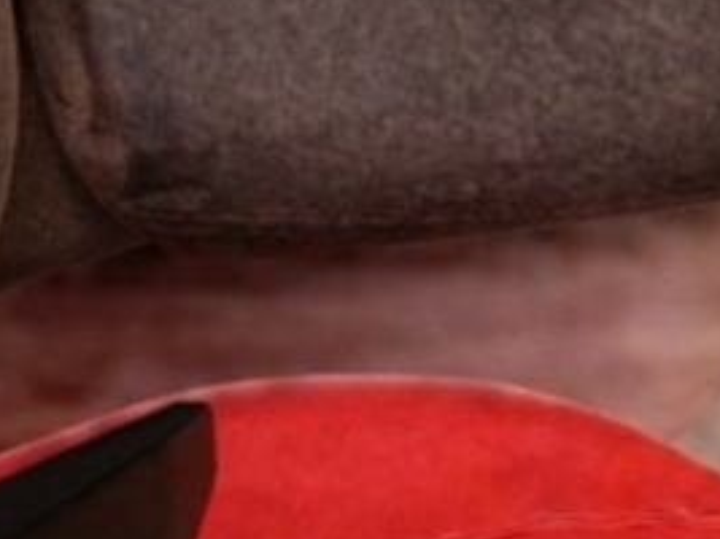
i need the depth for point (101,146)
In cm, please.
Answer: roughly 27.5 centimeters
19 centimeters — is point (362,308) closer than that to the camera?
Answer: no
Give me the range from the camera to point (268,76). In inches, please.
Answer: roughly 9.8 inches
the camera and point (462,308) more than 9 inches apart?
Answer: yes
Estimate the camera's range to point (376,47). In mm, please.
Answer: roughly 237 millimeters
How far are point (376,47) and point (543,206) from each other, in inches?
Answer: roughly 2.9 inches
